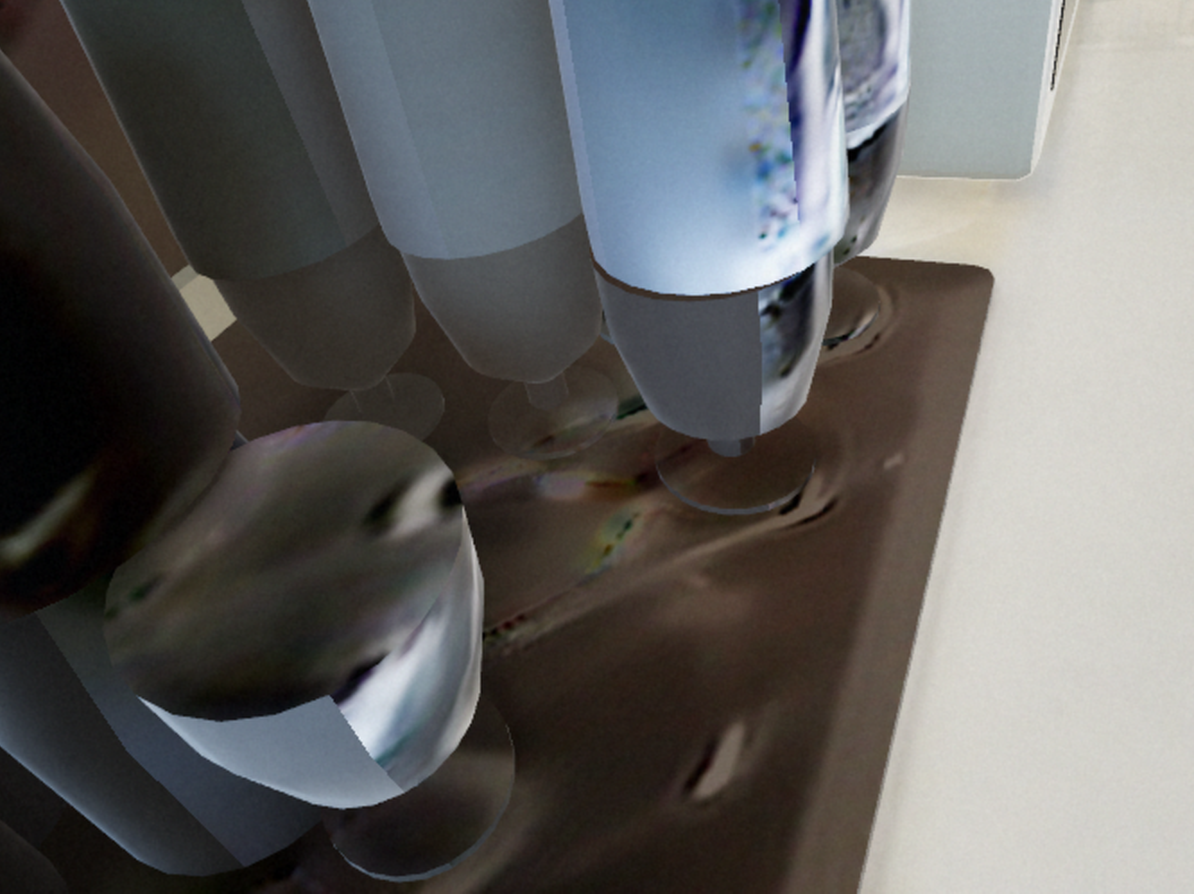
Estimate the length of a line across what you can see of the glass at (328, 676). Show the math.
Real span ~ 5.5 cm
Endpoints: (234, 773), (469, 531)
Span in the image = sqrt((469 - 234)**2 + (773 - 531)**2) = 337 px
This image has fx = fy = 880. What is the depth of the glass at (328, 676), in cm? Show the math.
Depth = focal length * real span / span in the image = 880 * 5.5 / 337 = 14.4 cm
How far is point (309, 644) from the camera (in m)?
0.14
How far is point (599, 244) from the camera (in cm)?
22.2
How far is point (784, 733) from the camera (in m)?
0.21
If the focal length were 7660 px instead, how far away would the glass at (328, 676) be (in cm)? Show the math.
Depth = focal length * real span / span in the image = 7660 * 5.5 / 337 = 125.0 cm
